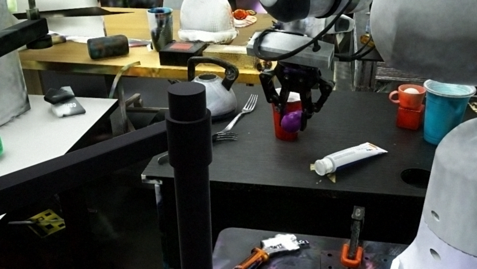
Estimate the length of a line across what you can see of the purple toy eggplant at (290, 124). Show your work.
Real span ≈ 3.9 cm
Endpoints: (290, 133), (291, 112)
Span in pixels = √((291 − 290)² + (133 − 112)²) = 21 px
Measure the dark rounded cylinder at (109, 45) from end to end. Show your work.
Real span ≈ 12.4 cm
Endpoints: (88, 49), (128, 43)
Span in pixels = √((128 − 88)² + (49 − 43)²) = 40 px
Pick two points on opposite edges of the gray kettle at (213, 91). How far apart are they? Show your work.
Real span ≈ 15.1 cm
Endpoints: (213, 56), (213, 122)
Span in pixels = 122 − 56 = 66 px
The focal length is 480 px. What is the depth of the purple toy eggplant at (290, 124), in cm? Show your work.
Depth = focal length × real span ÷ span in pixels = 480 × 3.9 ÷ 21 = 89.1 cm
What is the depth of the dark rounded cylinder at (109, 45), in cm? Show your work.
Depth = focal length × real span ÷ span in pixels = 480 × 12.4 ÷ 40 = 148.8 cm
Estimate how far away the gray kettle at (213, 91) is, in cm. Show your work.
Depth = focal length × real span ÷ span in pixels = 480 × 15.1 ÷ 66 = 109.8 cm
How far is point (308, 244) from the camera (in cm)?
70.2
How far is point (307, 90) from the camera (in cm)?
84.6
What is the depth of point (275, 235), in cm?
71.5
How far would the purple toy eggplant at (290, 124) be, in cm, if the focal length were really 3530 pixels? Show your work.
Depth = focal length × real span ÷ span in pixels = 3530 × 3.9 ÷ 21 = 655.6 cm
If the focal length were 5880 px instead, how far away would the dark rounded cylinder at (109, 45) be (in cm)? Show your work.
Depth = focal length × real span ÷ span in pixels = 5880 × 12.4 ÷ 40 = 1822.8 cm
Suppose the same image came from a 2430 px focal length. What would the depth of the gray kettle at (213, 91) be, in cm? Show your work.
Depth = focal length × real span ÷ span in pixels = 2430 × 15.1 ÷ 66 = 556.0 cm
